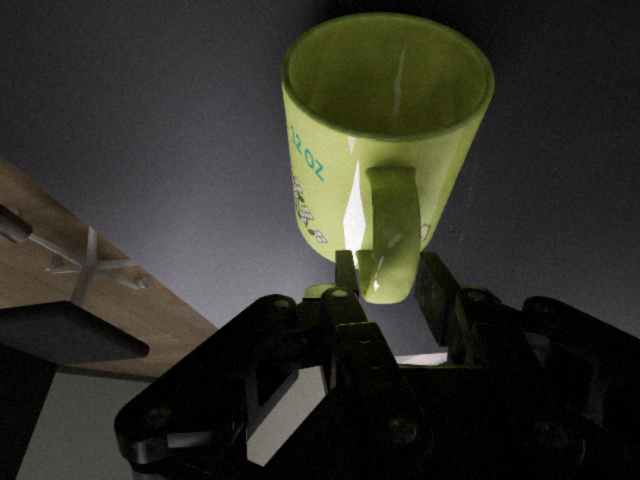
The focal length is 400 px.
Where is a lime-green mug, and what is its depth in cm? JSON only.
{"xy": [383, 165], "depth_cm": 14.7}
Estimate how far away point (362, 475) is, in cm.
6.7
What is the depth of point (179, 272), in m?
0.389
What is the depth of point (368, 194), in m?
0.162
